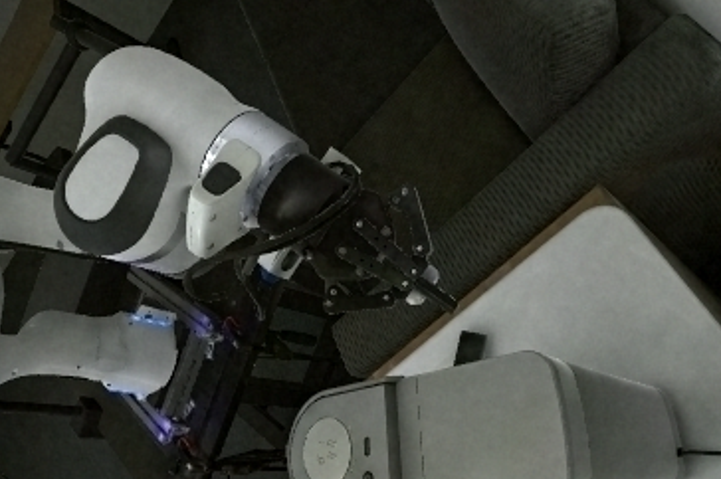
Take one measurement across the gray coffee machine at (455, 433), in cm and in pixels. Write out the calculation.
Physical span ~ 38.6 cm
Opposite edges: (287, 446), (675, 417)
Span in the image = sqrt((675 - 287)**2 + (446 - 417)**2) = 389 px
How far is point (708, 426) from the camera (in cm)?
59.5
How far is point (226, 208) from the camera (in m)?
0.428
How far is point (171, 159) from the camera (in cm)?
44.9
